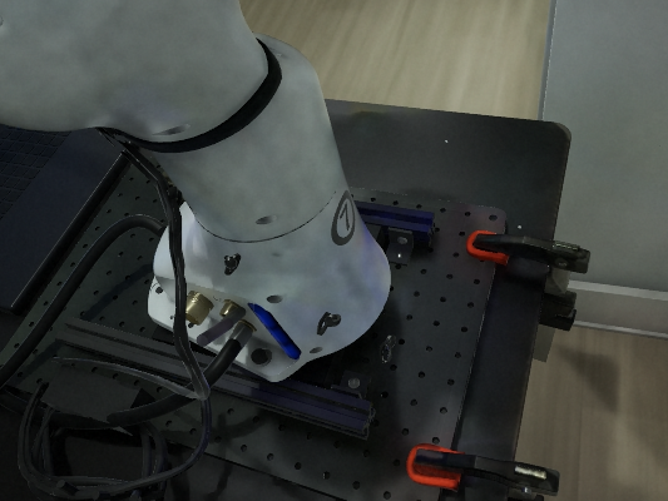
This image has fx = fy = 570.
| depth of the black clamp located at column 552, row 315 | 58.2 centimeters |
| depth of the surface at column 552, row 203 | 57.7 centimeters |
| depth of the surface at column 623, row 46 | 78.1 centimeters |
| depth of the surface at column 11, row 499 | 51.5 centimeters |
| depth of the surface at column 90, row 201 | 69.4 centimeters |
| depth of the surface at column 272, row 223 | 36.0 centimeters |
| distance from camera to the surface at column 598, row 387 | 125.6 centimeters |
